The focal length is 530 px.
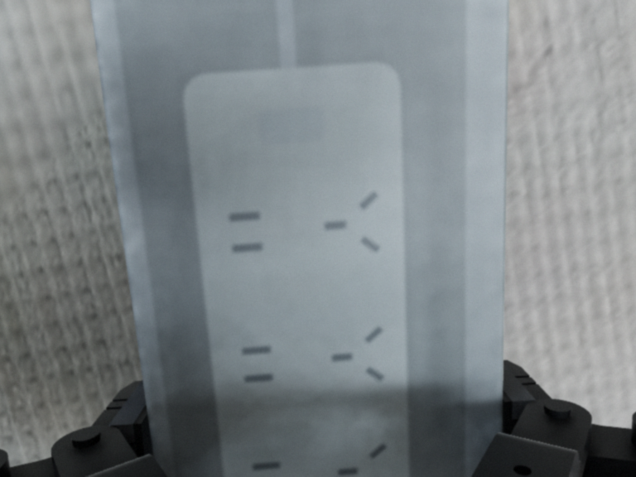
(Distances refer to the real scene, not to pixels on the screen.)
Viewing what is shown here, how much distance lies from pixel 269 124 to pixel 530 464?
70mm

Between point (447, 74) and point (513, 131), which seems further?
point (513, 131)

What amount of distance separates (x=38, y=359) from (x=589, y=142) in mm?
251

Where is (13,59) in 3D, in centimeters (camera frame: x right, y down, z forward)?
(-11.9, -7.0, 21.3)

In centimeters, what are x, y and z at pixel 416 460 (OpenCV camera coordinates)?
(2.1, 4.7, 11.2)

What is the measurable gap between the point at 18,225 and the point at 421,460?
0.19 metres

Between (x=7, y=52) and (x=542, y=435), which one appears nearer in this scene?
(x=542, y=435)

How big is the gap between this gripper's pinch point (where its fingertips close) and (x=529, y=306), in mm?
124

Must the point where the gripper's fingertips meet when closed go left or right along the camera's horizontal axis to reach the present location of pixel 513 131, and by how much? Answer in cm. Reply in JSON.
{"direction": "right", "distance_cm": 8.0}

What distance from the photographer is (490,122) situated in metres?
0.10

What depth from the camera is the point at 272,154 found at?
99 mm

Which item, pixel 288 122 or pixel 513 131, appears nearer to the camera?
pixel 288 122

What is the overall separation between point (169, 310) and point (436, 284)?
0.173 ft

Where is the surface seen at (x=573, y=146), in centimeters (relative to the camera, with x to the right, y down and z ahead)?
(10.7, -3.9, 22.0)

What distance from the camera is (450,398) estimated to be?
0.358 feet

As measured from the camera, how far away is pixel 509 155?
22.1 centimetres

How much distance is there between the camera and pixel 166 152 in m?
0.10

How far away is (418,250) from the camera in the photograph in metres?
0.10

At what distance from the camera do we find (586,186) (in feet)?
0.73

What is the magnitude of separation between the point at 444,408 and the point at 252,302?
0.149 ft

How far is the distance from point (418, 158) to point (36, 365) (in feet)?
0.67

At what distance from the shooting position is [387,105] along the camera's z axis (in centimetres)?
9.7

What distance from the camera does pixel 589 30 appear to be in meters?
0.21

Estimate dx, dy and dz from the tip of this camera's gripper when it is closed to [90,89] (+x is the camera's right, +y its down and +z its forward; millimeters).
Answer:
(-92, -100, 66)

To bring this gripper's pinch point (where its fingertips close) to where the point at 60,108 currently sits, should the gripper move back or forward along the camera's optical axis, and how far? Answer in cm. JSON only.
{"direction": "forward", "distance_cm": 6.6}
